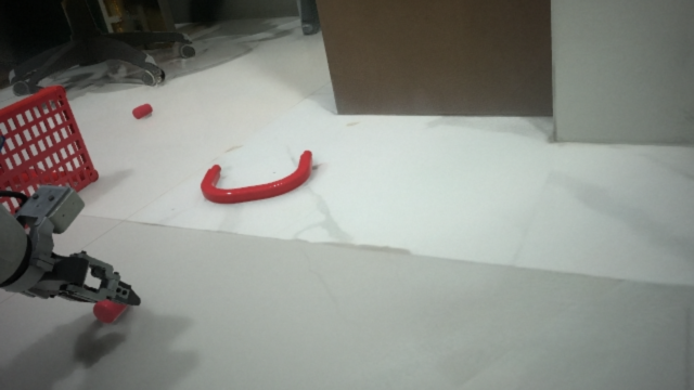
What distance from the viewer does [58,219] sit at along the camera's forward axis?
557 millimetres

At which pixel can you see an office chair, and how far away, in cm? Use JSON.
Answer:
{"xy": [84, 46], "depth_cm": 177.8}

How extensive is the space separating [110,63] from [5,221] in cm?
177.2

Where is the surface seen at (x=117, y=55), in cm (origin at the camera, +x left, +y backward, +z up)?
(67.0, -172.1, 40.7)

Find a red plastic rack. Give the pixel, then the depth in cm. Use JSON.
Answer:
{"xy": [10, 180], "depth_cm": 89.7}

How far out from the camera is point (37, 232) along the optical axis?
1.758ft

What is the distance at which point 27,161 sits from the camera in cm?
92.9

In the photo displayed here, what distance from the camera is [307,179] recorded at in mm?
905

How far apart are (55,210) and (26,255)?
0.174 ft

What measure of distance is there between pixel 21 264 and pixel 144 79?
4.112ft

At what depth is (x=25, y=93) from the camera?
190.9 centimetres

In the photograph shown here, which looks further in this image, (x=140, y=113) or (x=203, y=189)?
(x=140, y=113)

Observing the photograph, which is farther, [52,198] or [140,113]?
[140,113]

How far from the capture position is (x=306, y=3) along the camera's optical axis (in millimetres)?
1957

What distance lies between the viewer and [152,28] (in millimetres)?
2245

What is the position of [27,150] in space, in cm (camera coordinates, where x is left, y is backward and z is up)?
(50.4, -92.9, 7.1)

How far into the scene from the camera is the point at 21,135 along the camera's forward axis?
91.8cm

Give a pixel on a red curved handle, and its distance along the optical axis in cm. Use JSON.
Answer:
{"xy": [269, 187], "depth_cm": 86.4}

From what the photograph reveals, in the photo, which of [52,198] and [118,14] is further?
[118,14]

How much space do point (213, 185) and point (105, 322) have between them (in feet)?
1.01
